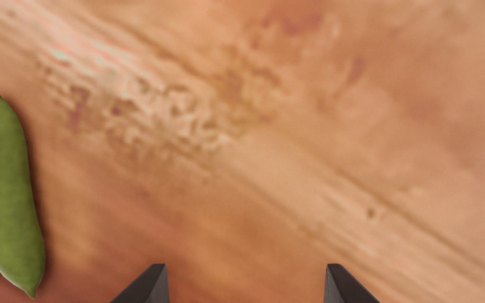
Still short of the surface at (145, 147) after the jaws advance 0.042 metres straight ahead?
No

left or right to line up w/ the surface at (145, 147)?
left

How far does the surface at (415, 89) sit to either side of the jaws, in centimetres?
right 4

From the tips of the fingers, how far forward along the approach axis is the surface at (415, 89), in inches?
1

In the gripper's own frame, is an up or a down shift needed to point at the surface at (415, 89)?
up

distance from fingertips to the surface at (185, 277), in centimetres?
2

